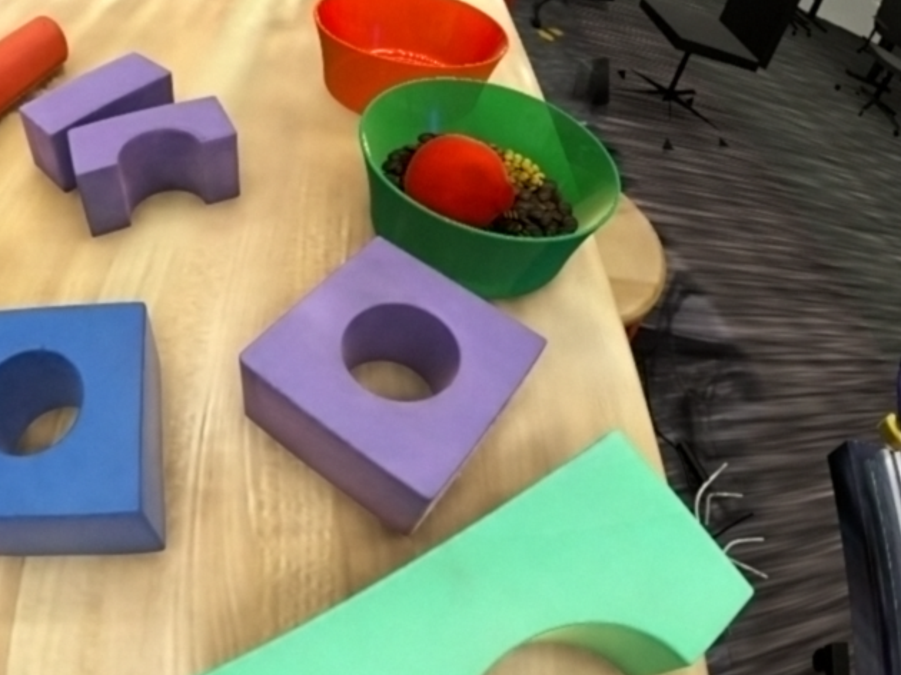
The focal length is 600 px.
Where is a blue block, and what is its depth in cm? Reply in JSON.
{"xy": [37, 361], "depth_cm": 17.1}
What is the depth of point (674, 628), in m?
0.144
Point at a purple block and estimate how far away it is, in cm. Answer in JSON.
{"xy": [302, 371], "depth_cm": 18.3}
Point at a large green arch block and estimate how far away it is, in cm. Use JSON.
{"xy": [634, 584], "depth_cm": 15.3}
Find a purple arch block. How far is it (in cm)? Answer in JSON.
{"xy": [126, 170], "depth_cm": 24.8}
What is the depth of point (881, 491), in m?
0.342
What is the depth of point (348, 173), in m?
0.311
